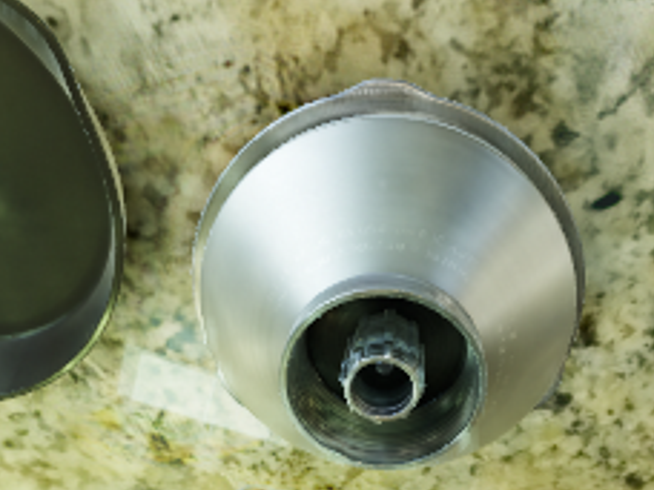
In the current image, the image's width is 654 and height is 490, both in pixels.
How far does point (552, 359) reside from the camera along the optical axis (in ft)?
0.58

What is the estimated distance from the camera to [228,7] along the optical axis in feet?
0.70

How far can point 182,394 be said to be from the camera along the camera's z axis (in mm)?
255

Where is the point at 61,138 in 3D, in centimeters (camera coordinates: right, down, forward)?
(-8.6, -3.0, 22.7)

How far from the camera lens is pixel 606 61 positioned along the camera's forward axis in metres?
0.20

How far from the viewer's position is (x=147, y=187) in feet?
0.76

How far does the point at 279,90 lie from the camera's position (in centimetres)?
21.6

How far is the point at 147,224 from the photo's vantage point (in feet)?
0.78

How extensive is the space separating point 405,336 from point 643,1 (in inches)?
5.32

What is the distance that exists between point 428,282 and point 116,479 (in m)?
0.21

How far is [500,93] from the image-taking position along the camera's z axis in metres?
0.20

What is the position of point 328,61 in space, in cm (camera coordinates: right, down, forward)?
(0.5, -5.6, 21.1)
